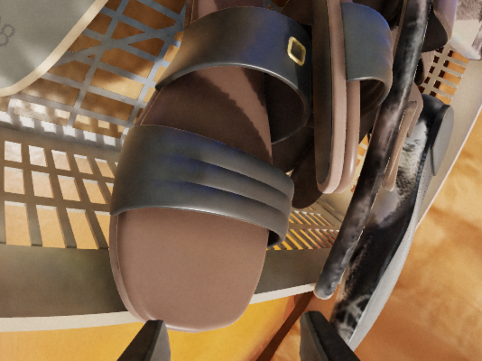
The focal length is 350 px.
Q1. Specify the displacement of the fingertips to the brown sandal @ column 346, row 64, resolved along the gripper's left-right, up-down and forward-back axes. No need to be exact.
A1. 4 cm to the right, then 6 cm up, then 7 cm forward

Q2. Quick one: in the hand's frame, is the shoe @ column 379, row 163 up or down from the tool line, and how far? No need to be exact.
A2. 1 cm up

Q3. How far left/right must the TCP travel to sit in line with the shoe @ column 379, row 163? No need to be exact.
A3. 8 cm to the right

